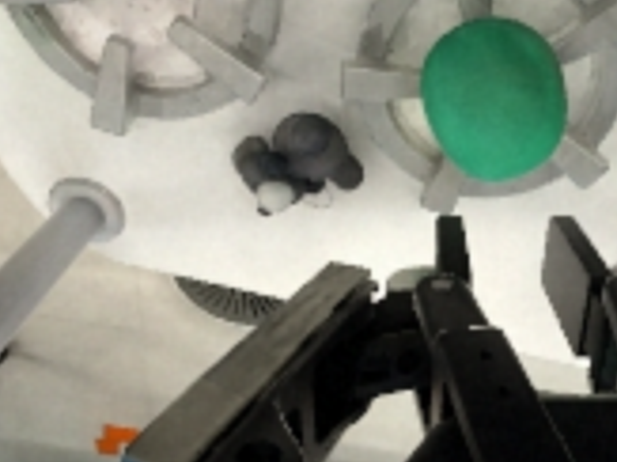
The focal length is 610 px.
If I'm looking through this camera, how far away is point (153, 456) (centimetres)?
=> 8.2 cm
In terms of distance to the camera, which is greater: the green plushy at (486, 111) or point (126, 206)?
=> point (126, 206)
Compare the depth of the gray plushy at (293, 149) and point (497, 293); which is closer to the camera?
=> the gray plushy at (293, 149)
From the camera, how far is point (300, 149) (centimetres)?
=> 29.4 cm
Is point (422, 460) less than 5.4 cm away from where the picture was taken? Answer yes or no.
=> no
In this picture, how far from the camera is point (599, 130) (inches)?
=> 11.2 in
